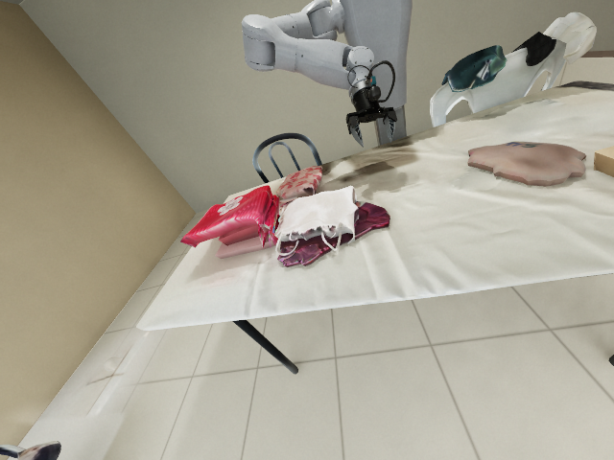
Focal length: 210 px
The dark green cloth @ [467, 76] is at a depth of 29 in.
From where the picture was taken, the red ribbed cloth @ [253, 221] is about 25 in away.
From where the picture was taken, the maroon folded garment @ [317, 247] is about 22 in away.
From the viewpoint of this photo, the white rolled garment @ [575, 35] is 26 in away.
